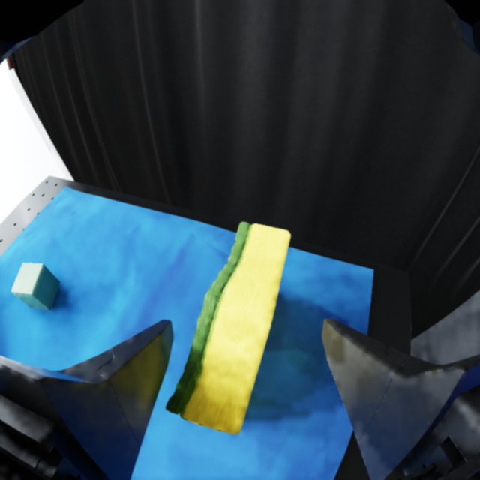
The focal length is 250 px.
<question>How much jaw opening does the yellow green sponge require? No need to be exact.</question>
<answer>0.03 meters</answer>
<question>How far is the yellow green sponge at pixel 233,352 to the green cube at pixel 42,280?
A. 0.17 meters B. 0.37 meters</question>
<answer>A</answer>
